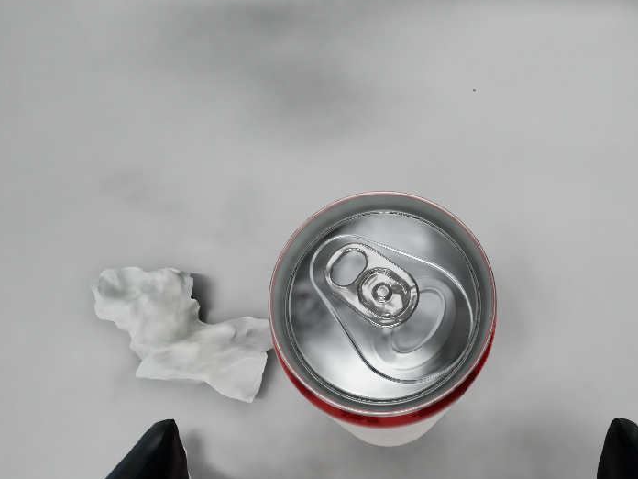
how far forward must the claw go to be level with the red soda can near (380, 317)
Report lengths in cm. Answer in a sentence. The forward offset of the red soda can near (380, 317) from the gripper's fingertips along the gripper's pointing direction is 0.8 centimetres.
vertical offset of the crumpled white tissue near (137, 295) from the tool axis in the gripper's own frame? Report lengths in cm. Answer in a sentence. The gripper's vertical error to the crumpled white tissue near (137, 295), expressed in its own frame, is 3.3 centimetres down.
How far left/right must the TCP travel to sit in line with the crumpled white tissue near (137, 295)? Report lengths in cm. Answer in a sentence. The sideways correction needed to align the end effector with the crumpled white tissue near (137, 295) is 11.9 centimetres left.
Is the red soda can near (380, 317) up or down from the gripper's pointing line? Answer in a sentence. For pointing at the red soda can near (380, 317), the required vertical shift in the tool frame is up.
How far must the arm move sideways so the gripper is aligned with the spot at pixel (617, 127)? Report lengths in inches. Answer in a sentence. To be in line with the spot at pixel (617, 127), the fingertips should slide 5.8 inches right.
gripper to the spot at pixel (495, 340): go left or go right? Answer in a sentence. For alignment with the spot at pixel (495, 340), the direction of travel is right.
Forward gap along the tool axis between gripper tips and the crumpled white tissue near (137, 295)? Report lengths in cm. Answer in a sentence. Along the gripper's pointing direction, the crumpled white tissue near (137, 295) lies ahead of the fingertips by 10.5 centimetres.
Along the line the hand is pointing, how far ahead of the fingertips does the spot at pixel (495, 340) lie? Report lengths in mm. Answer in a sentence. Along the gripper's pointing direction, the spot at pixel (495, 340) lies ahead of the fingertips by 115 millimetres.
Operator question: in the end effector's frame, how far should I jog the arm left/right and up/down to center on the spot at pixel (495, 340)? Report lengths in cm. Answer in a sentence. The sideways and vertical offset from the gripper's axis to the spot at pixel (495, 340) is 5.3 centimetres right and 6.8 centimetres down.
